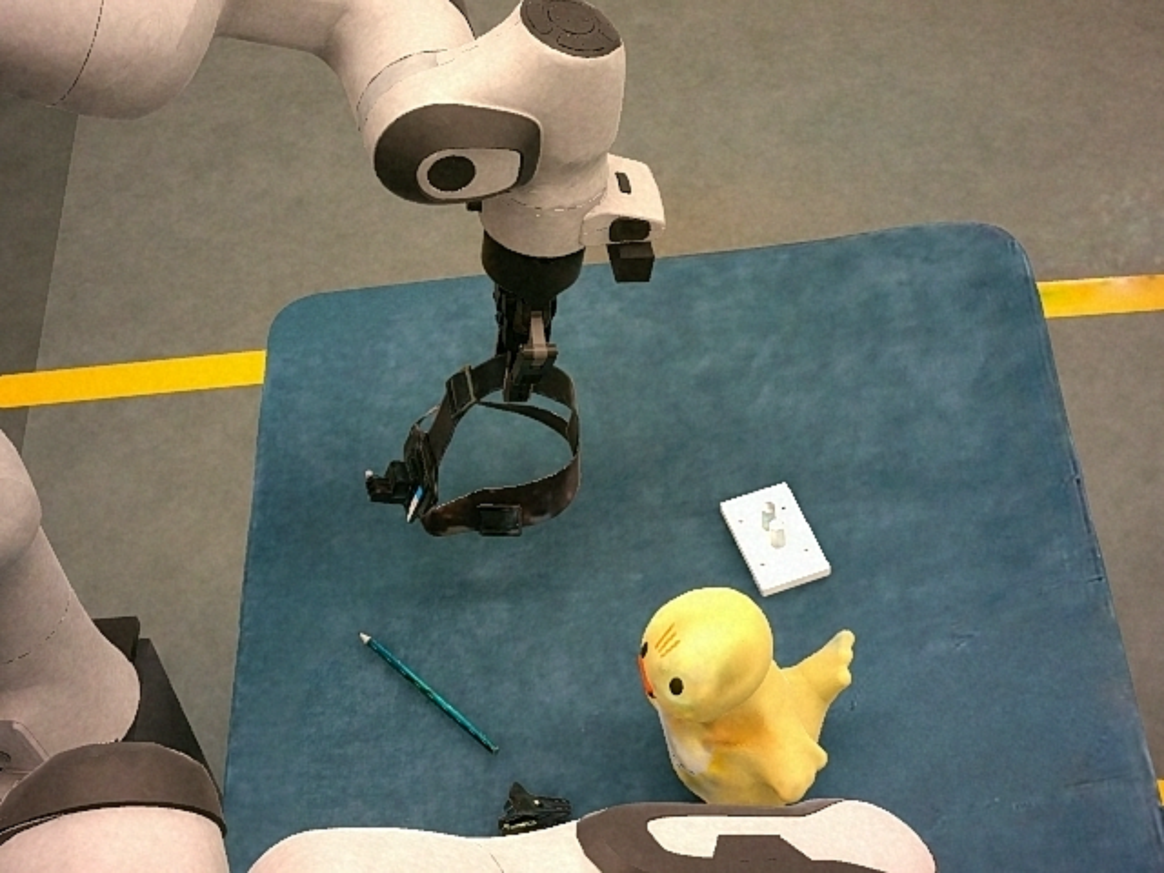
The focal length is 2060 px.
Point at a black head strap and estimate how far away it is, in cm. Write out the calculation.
Position in the image: (531, 501)
Endpoints: (403, 444), (579, 444)
Apparent span = 579 − 403 = 176 px
Real span ≈ 14.9 cm
Depth = focal length × real span ÷ apparent span = 2060 × 14.9 ÷ 176 = 174.4 cm
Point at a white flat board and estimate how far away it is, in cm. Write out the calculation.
Position in the image: (768, 531)
Endpoints: (742, 555), (807, 522)
Apparent span = √((807 − 742)² + (555 − 522)²) = 73 px
Real span ≈ 6.3 cm
Depth = focal length × real span ÷ apparent span = 2060 × 6.3 ÷ 73 = 177.8 cm
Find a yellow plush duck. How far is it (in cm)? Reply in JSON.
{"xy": [755, 732], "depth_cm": 148.2}
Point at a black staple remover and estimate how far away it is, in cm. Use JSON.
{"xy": [531, 810], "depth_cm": 155.5}
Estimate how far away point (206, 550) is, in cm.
279.4
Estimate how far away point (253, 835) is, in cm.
160.2
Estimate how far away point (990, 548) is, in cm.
170.5
